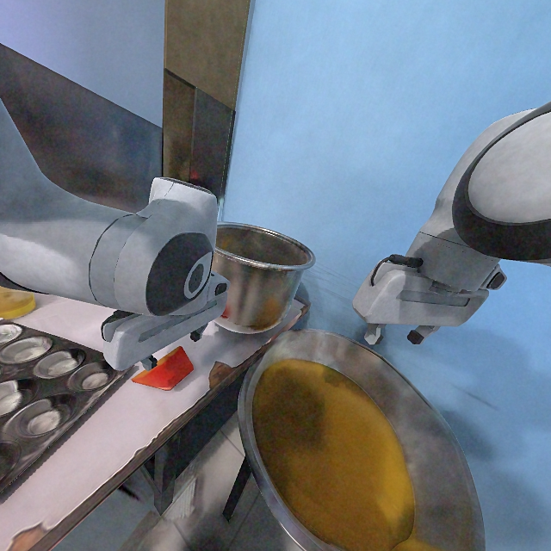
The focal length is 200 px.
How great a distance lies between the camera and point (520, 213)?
0.388ft

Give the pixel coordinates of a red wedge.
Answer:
(160, 378)

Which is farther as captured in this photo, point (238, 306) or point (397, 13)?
point (397, 13)

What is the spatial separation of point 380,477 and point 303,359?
371 mm

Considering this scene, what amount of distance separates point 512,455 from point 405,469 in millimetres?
516

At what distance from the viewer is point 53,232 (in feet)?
0.51

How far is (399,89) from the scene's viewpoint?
2.153 feet

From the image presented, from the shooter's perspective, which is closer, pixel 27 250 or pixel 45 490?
pixel 27 250

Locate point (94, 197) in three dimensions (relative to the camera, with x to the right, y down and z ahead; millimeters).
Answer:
(-611, -263, 678)

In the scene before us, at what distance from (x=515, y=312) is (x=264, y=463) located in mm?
854

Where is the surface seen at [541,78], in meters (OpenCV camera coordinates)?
(0.676, -0.499, 0.510)

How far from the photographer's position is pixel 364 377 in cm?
75.8

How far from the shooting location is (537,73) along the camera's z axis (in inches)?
20.16

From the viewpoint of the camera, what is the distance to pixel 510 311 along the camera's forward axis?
2.075 ft

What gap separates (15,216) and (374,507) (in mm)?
777

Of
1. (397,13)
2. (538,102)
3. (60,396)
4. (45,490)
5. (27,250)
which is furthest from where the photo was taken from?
(397,13)

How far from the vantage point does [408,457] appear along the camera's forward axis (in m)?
0.56

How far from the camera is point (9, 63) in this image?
0.46 meters
